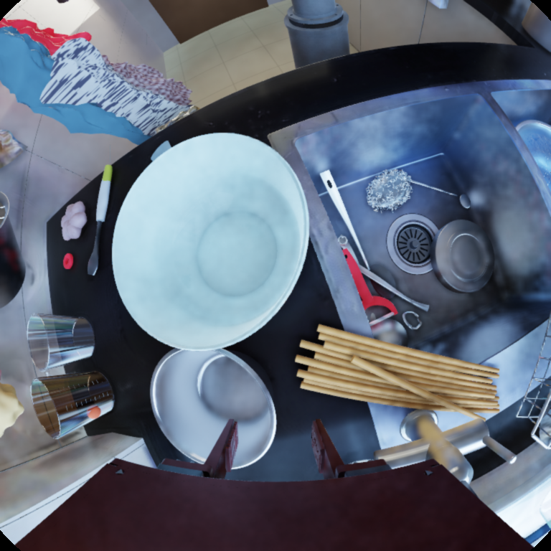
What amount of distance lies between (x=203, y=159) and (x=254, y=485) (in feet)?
0.828

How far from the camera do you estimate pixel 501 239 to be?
1.091 ft

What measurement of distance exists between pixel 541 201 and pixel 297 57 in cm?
64.6

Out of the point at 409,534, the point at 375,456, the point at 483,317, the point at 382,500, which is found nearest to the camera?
the point at 409,534

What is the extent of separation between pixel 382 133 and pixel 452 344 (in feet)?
1.061

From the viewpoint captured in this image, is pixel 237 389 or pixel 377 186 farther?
pixel 377 186

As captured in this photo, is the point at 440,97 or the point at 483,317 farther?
the point at 483,317

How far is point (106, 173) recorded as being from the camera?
1.104ft

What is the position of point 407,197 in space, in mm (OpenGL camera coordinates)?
(246, 145, -423)

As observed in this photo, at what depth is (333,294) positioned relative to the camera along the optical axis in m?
0.256

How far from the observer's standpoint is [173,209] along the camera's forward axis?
0.864 ft

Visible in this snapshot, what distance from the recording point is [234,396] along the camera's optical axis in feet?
0.881

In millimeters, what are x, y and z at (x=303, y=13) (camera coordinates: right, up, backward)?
(64, 594, -367)

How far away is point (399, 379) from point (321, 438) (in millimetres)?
114

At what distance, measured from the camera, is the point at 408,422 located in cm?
21.9

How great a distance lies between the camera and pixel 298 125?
28.2cm

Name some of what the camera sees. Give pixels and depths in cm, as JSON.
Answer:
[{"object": "large white bowl", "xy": [223, 255], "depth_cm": 28.4}, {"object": "wooden chopstick", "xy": [332, 369], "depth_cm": 23.9}, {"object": "wire caddy", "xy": [526, 416], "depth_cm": 16.2}, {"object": "transparent plastic cup", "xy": [64, 349], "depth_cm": 26.2}]

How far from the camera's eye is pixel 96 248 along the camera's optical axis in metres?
0.331
